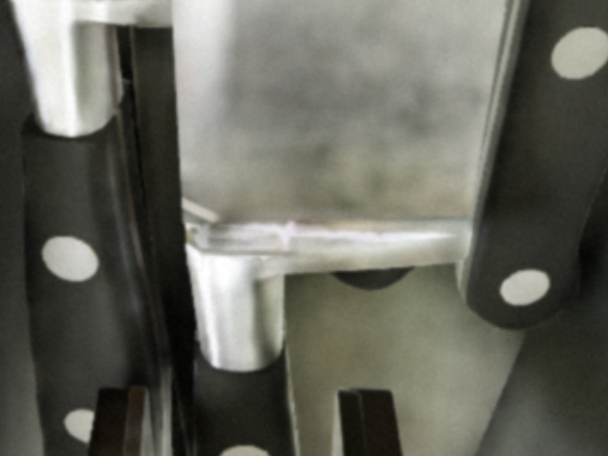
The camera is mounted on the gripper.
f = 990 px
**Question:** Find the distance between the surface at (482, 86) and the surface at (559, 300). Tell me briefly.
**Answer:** Best guess: 4.5 cm.

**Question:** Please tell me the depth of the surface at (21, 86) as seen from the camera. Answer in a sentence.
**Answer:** I'd estimate 12.9 cm.

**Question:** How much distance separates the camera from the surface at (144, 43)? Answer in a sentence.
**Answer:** It's 12.3 cm away.

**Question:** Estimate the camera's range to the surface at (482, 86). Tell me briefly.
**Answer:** Roughly 11.7 cm from the viewpoint.

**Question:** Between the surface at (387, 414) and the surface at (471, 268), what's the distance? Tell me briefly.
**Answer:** About 2.5 cm, straight-line.

